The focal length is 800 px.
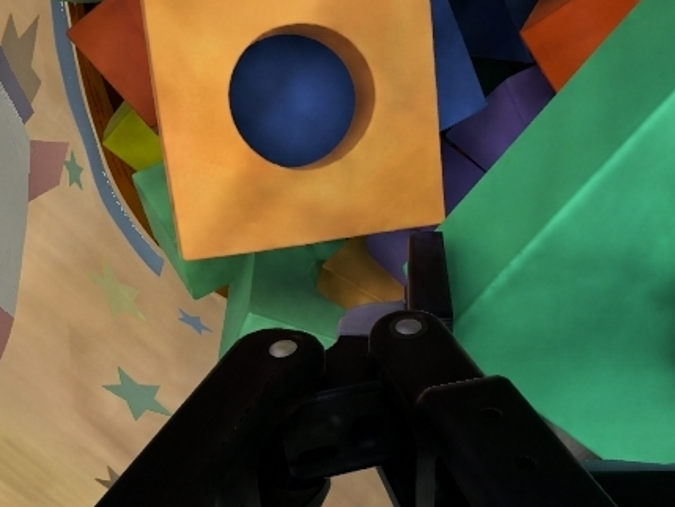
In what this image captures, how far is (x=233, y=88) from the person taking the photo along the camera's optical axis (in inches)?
8.89

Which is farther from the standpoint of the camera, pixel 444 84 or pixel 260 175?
pixel 444 84

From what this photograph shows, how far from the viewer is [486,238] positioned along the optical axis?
0.149 metres

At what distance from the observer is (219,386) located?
0.107 metres

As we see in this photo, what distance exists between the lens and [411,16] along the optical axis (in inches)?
8.47

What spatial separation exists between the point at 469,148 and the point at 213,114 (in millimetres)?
99

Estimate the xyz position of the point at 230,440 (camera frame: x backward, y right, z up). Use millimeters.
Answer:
(-96, -13, -23)

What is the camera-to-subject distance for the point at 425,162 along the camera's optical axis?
22.1 centimetres

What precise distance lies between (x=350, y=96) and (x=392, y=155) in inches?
1.07

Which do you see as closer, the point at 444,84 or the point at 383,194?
the point at 383,194

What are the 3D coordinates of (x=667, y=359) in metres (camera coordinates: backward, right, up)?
(-0.148, 0.063, -0.020)

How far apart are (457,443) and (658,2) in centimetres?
10.3

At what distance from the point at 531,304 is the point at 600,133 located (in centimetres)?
3.2

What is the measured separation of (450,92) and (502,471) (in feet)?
0.575

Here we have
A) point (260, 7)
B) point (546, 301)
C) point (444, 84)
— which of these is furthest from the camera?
point (444, 84)

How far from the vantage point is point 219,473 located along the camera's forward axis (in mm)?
91

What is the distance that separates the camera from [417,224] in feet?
0.731

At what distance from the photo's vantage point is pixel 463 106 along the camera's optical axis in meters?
0.243

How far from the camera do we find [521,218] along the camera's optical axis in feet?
0.469

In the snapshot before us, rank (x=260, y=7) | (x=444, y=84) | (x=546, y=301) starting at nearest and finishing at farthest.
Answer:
(x=546, y=301) < (x=260, y=7) < (x=444, y=84)

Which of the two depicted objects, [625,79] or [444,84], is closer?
[625,79]

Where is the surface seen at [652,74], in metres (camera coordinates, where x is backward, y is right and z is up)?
(-0.136, 0.054, 0.031)

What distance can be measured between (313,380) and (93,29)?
17.7cm
